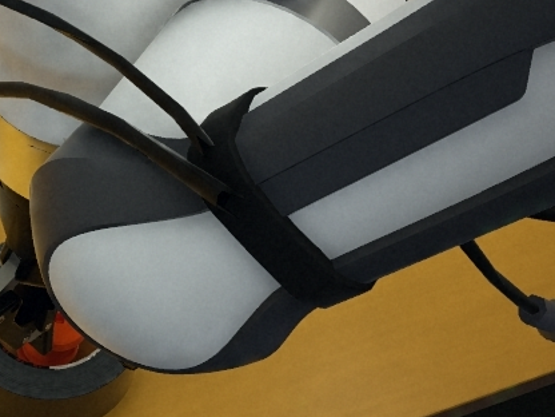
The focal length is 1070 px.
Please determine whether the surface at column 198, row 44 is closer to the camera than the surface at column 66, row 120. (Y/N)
Y
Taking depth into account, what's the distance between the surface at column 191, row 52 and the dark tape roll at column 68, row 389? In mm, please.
Approx. 314 mm
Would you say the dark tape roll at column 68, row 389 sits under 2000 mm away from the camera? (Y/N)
Y
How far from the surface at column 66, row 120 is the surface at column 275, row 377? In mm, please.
Approx. 321 mm
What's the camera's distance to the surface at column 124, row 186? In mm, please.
Approx. 320 mm
